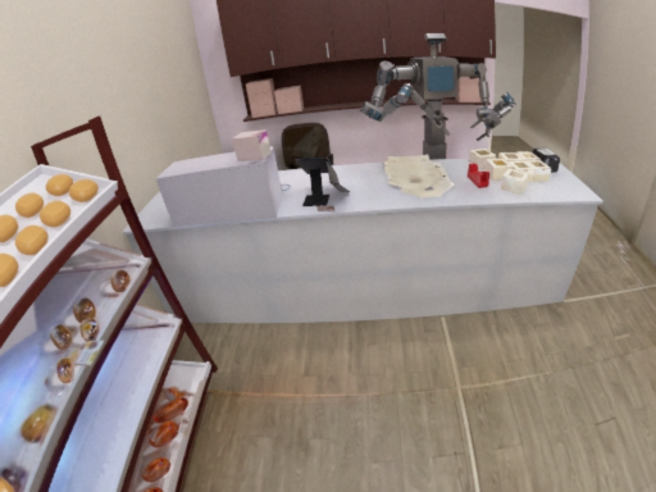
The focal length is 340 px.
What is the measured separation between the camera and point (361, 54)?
2.65m

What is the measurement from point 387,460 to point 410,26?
3.19m

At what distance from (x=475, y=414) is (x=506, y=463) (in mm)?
334

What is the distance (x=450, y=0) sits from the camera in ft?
7.46

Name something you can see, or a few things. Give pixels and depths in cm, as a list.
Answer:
- small cube-shaped box (254, 140): 155.3 cm
- loose box blank (441, 186): 181.7 cm
- black tablet (317, 163): 174.3 cm
- red tape dispenser (474, 177): 181.3 cm
- cream box blank (417, 168): 202.0 cm

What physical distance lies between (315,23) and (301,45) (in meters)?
0.24

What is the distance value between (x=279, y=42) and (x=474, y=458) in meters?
3.35

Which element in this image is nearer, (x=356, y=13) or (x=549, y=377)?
(x=549, y=377)

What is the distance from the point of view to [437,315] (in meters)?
2.17

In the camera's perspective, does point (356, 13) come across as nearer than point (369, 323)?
No

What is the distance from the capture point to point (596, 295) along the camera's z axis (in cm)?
201.7

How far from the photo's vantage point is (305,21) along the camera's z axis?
2.49m

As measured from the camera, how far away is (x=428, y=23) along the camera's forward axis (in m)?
2.43

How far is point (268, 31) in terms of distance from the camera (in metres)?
2.56

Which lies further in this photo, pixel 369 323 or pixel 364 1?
pixel 364 1

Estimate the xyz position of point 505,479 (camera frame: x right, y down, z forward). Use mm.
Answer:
(865, 1140, 1212)

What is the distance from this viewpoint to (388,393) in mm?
1750

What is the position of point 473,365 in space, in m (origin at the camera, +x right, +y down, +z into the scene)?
(0.867, 0.715, 1.803)
